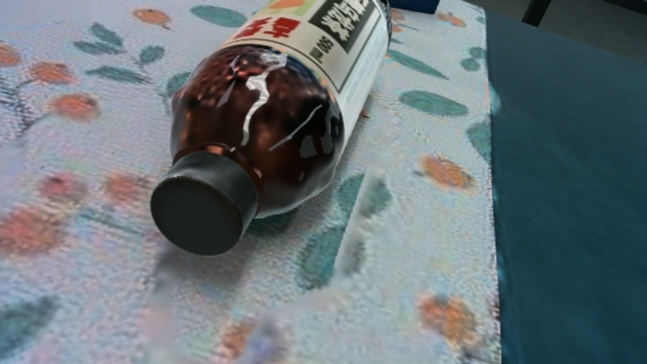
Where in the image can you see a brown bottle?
(304,54)

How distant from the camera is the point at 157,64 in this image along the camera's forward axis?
307 millimetres

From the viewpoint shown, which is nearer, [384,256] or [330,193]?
[384,256]

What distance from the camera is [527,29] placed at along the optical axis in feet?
1.765

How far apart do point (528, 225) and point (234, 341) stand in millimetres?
162

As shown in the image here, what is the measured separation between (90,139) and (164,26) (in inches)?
4.82

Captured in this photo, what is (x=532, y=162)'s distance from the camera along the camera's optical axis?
33.6 cm

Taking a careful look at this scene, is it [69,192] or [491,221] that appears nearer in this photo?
[69,192]

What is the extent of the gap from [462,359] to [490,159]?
147mm

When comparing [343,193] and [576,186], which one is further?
[576,186]

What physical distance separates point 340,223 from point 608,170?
0.652ft

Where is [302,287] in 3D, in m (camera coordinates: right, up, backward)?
(-0.007, -0.038, -0.211)

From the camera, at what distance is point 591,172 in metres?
0.347

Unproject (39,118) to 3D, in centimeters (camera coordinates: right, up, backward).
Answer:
(-11.8, 2.6, -24.5)

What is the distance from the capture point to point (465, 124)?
34.9 centimetres

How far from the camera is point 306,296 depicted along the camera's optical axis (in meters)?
0.208

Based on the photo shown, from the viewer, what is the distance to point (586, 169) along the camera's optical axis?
348mm

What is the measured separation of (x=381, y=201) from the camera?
0.870 ft
